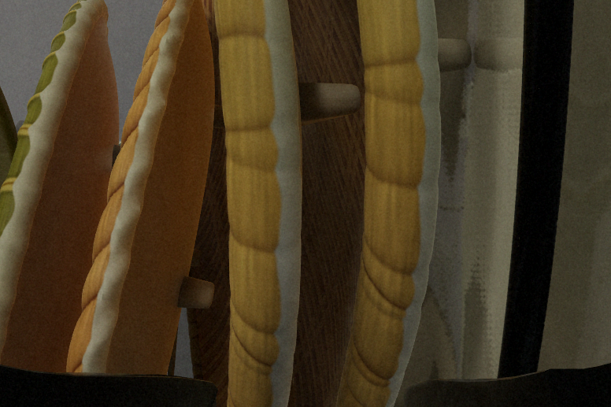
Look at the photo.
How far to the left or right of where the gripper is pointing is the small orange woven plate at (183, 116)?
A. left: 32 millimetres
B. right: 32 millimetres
A

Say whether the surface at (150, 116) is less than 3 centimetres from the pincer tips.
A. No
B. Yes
A

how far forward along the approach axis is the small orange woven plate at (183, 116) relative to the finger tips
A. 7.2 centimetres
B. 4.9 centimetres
A

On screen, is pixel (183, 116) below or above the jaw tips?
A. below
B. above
B

